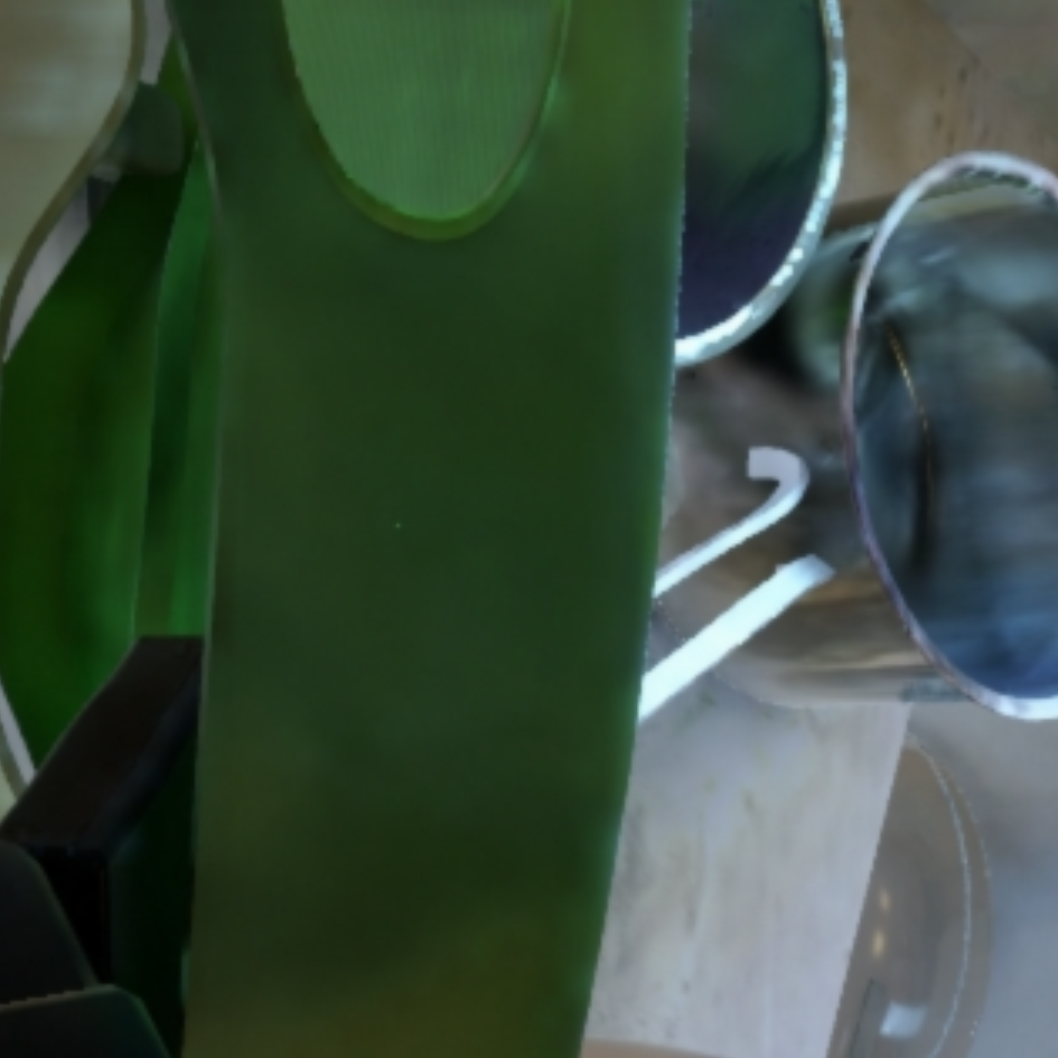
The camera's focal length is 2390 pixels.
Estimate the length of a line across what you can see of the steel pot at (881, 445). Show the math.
True size ~ 15.4 cm
Opposite edges: (905, 188), (909, 704)
Apparent size = sqrt((909 - 905)**2 + (704 - 188)**2) = 516 px
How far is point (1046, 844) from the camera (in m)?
1.158
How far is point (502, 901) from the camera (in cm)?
14.0
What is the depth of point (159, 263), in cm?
33.8
